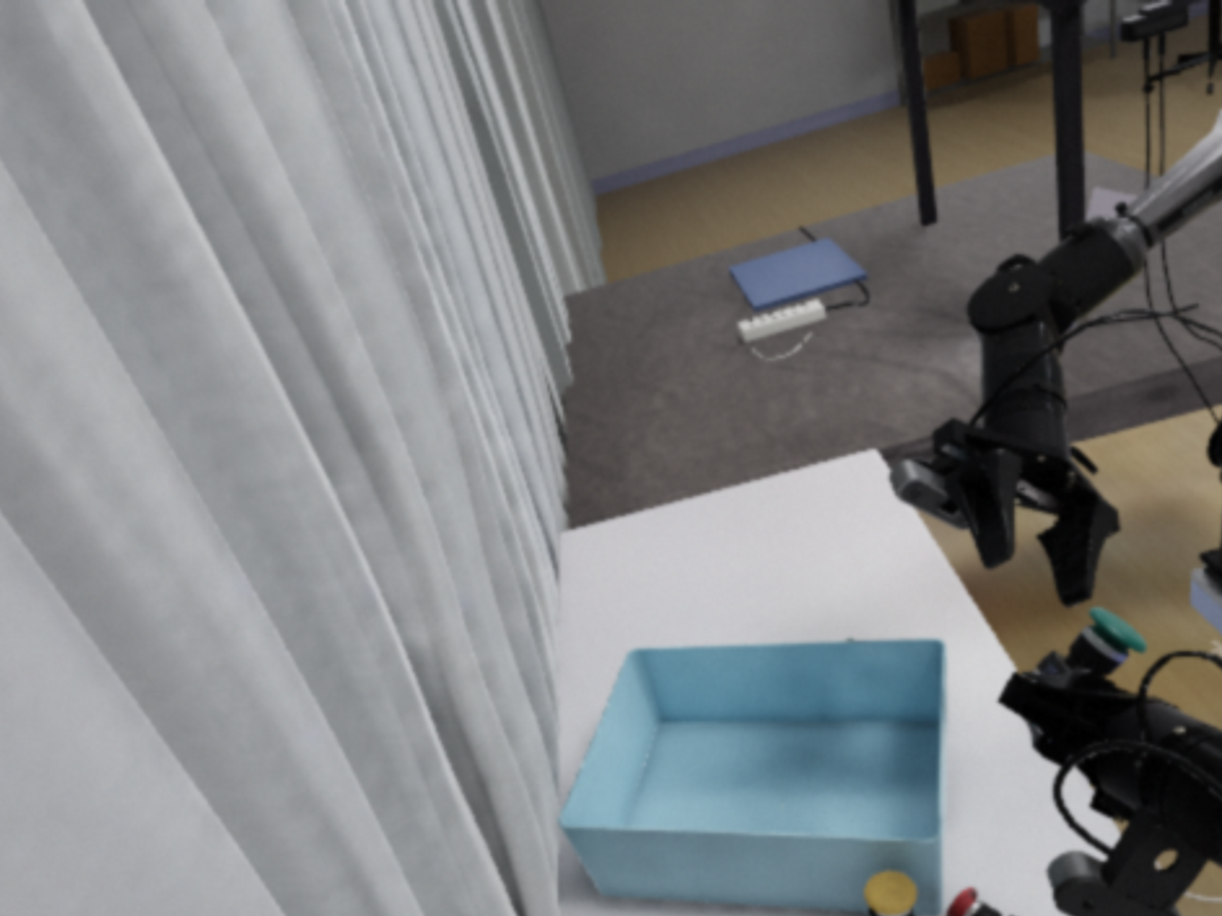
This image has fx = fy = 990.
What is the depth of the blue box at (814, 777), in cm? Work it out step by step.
True size ≈ 33.4 cm
Edge pixels: (576, 777), (946, 777)
Size in the image = 946 - 576 = 370 px
Distance from the camera = focal length × true size / size in the image = 990 × 33.4 / 370 = 89.4 cm
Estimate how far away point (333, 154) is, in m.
0.577
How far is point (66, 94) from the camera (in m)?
0.344
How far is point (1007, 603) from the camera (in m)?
2.208
